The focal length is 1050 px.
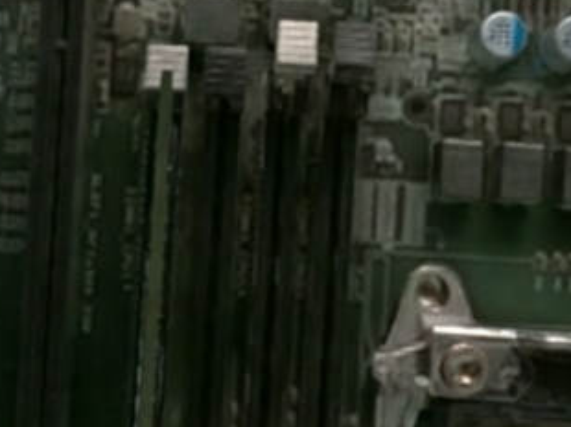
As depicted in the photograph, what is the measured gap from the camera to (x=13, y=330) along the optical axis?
18.2 cm

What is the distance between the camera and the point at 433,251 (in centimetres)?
18.8

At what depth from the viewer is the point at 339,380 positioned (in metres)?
0.181

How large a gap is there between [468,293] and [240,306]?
0.132 ft

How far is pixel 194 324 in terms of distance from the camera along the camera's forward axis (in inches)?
7.05

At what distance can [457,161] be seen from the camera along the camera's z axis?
18.2 cm

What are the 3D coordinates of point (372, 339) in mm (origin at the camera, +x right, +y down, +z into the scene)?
(15, 22, 187)

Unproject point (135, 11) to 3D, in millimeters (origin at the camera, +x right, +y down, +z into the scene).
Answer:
(-27, -36, 184)

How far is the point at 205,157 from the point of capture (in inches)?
7.07

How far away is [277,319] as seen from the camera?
18.0 centimetres

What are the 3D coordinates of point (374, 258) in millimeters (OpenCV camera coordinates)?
(16, 8, 187)

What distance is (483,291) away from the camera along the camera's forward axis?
0.618ft

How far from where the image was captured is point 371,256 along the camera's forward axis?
187mm
